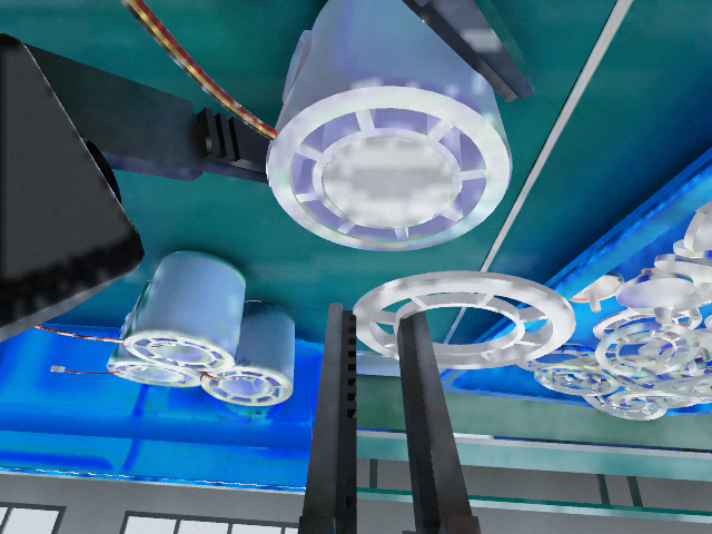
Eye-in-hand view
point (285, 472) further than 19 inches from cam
No
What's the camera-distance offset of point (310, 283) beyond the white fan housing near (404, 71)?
About 7.3 inches
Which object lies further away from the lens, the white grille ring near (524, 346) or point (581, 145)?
Point (581, 145)
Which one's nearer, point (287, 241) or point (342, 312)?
Point (342, 312)
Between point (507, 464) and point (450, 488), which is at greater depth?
Point (507, 464)
